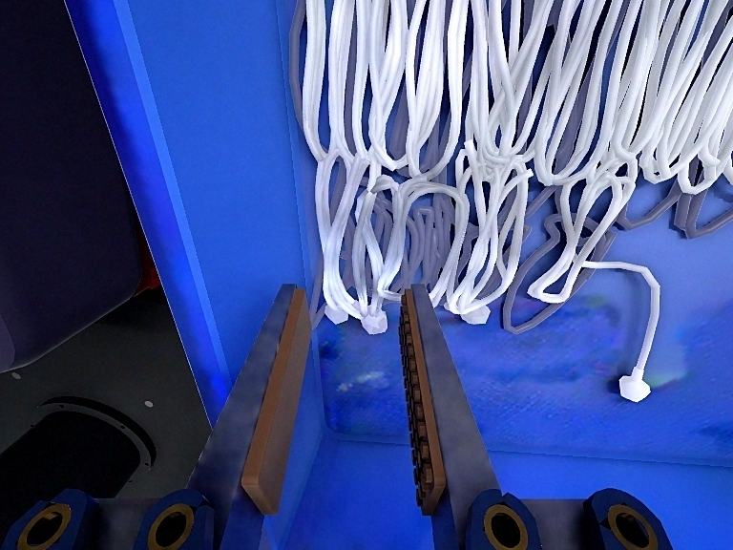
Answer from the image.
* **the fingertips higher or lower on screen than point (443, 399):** Higher.
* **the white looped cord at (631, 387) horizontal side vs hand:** Right.
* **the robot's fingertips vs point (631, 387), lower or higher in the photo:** Higher.
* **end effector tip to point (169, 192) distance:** 2.6 in.
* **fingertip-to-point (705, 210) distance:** 7.6 in.
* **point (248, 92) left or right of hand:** Left.
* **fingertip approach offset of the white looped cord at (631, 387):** 1.5 in.
